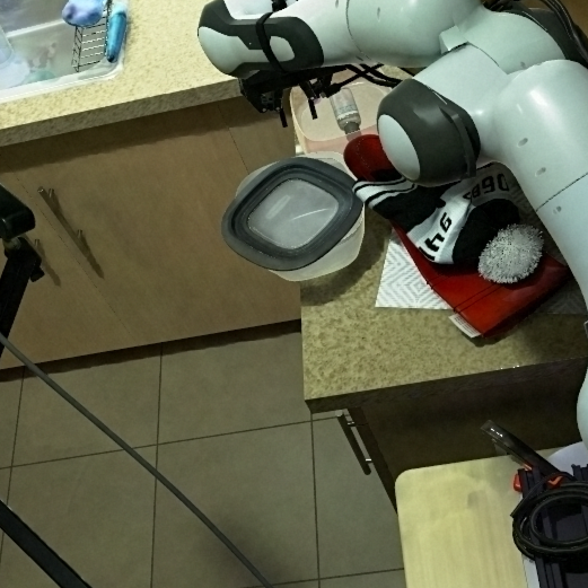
<question>Distance from camera to the blue utensil at (117, 23): does it exceed 1 metre? Yes or no?</question>
<answer>Yes</answer>
<question>camera to the surface at (185, 309) distance pls</question>
<answer>2.36 metres</answer>
<question>What is the true 3D distance from the blue utensil at (117, 23) to the surface at (221, 480)?</question>
<answer>0.98 metres</answer>
<question>what is distance of the surface at (172, 159) to the camera</question>
<answer>1.97 metres</answer>
<question>Let me know the depth of the surface at (176, 312).</question>
<answer>2.37 metres</answer>
<question>If you measured straight from the surface at (46, 270) to the surface at (176, 312) with a ruler, what would you get?</question>
<answer>0.30 metres</answer>
<question>what depth is the surface at (182, 484) at</question>
<answer>2.35 metres</answer>
